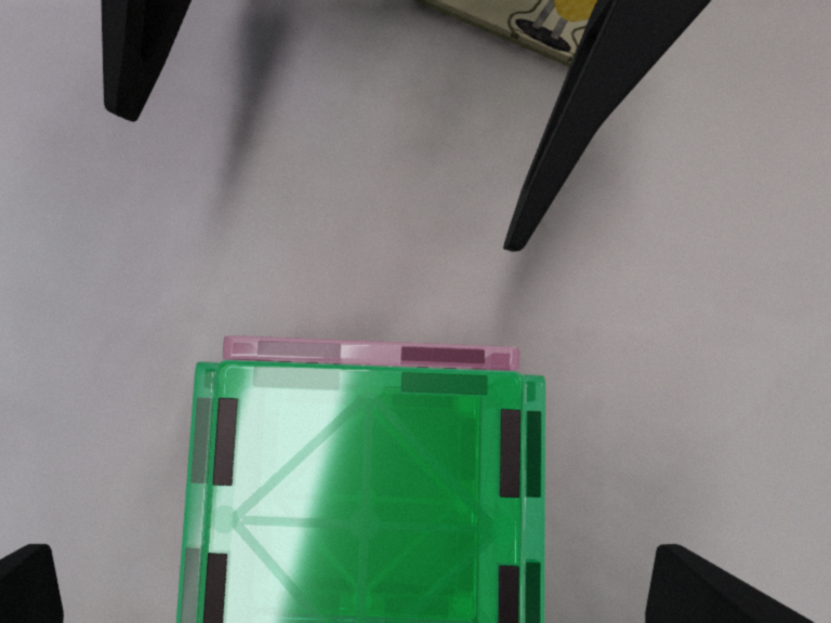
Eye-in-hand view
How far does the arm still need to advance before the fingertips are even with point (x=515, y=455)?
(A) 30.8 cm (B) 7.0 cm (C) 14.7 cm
B
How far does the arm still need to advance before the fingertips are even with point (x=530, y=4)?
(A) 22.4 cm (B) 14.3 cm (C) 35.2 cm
A
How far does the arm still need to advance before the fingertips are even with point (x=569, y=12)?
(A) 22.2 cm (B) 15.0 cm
A
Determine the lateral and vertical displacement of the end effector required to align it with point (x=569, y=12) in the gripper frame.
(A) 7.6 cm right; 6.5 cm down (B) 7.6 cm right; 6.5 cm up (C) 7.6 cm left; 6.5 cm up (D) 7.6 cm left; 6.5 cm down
B
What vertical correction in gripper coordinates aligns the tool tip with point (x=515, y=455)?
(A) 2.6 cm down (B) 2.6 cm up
A
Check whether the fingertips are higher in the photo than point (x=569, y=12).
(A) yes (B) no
B
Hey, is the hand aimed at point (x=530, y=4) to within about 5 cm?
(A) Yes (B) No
B
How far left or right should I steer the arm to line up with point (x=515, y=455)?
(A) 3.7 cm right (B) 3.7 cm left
A
